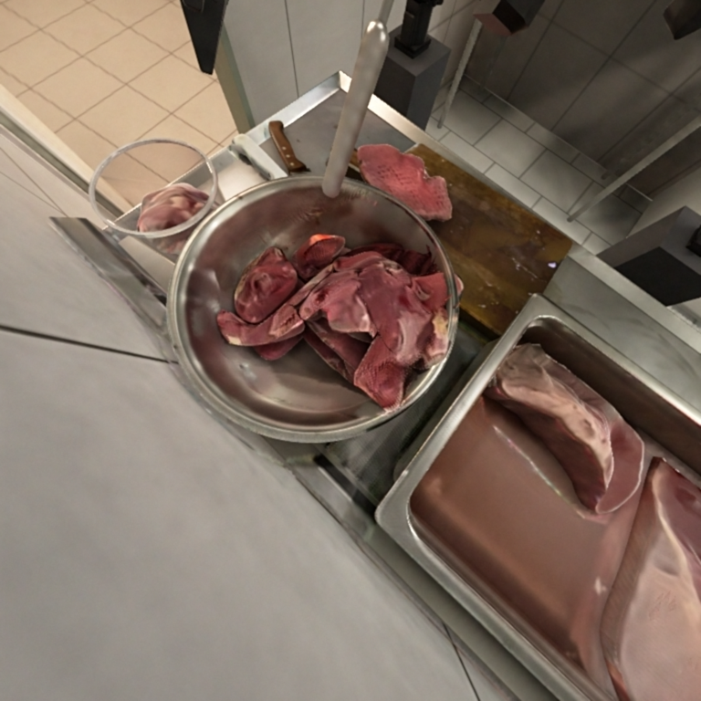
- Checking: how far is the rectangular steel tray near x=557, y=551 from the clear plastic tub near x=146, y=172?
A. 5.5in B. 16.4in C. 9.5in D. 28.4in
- D. 28.4in
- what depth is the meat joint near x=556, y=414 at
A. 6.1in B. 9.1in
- B. 9.1in
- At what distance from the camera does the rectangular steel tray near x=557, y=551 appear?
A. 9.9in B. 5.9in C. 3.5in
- A. 9.9in
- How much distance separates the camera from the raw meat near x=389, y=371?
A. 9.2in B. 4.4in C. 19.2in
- A. 9.2in
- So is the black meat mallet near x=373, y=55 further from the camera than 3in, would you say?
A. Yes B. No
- A. Yes
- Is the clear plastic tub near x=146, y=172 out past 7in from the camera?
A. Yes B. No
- A. Yes
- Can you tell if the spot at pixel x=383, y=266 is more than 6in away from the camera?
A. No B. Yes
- B. Yes
